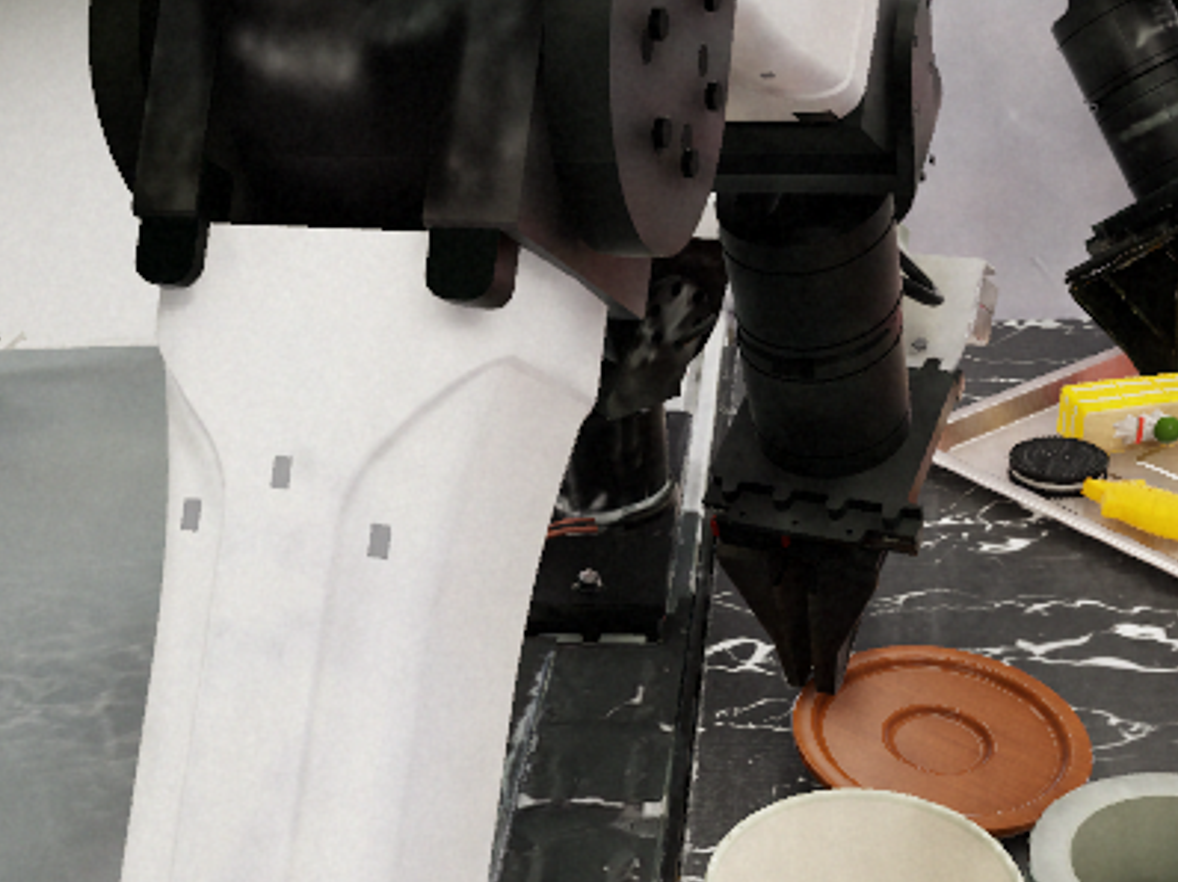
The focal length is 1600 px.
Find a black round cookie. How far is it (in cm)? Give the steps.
Position in the image: (1064, 469)
Opposite edges: (1010, 467), (1109, 467)
Apparent size = 1109 - 1010 = 99 px
Real size ≈ 4.7 cm
Distance = focal length × real size / apparent size = 1600 × 4.7 / 99 = 76.0 cm
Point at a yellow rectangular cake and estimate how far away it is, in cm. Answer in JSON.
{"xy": [1135, 415], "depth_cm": 81.6}
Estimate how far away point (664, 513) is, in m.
0.790
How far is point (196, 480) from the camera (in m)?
0.251
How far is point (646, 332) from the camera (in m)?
0.728
